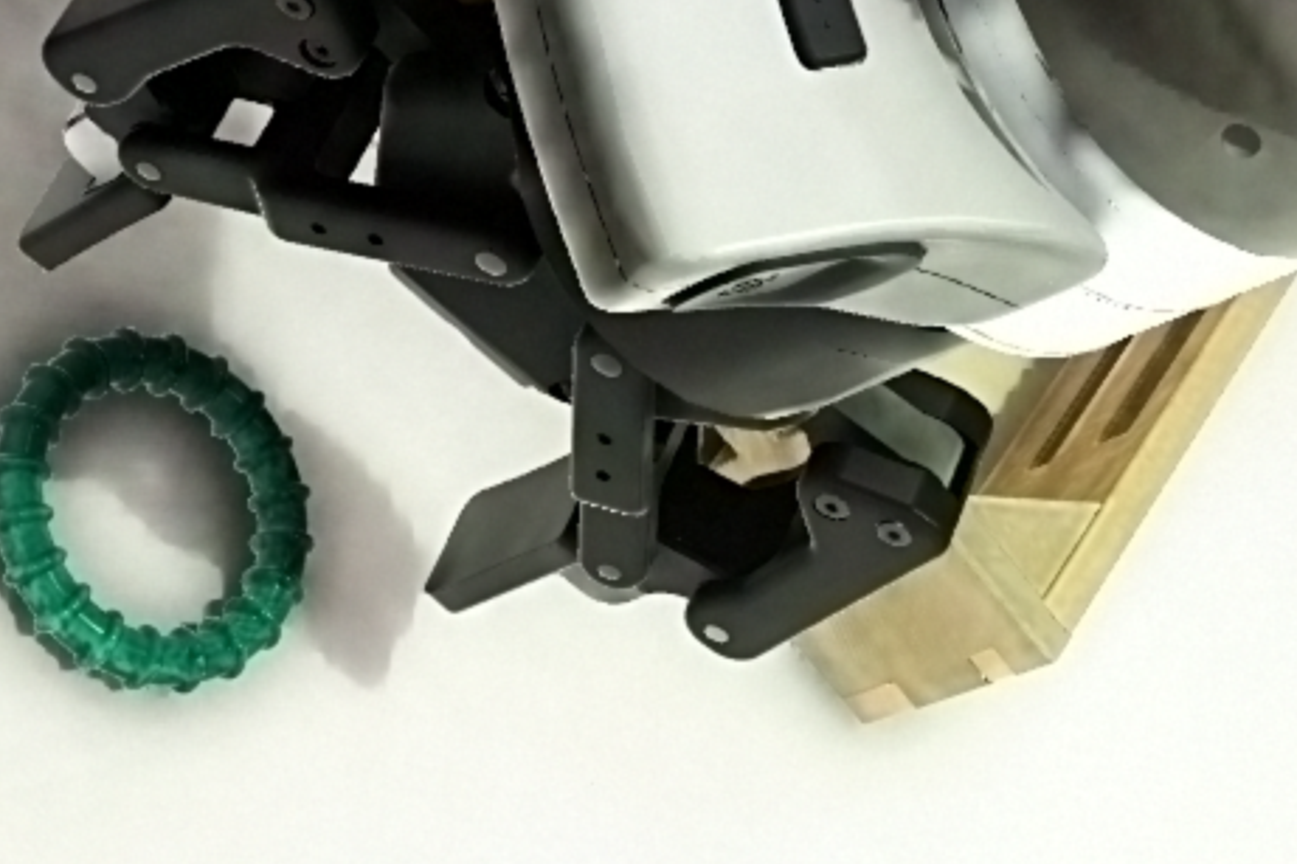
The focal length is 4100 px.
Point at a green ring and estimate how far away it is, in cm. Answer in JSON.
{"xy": [68, 603], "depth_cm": 67.8}
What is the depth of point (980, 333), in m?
0.537
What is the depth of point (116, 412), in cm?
71.2
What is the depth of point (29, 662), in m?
0.683
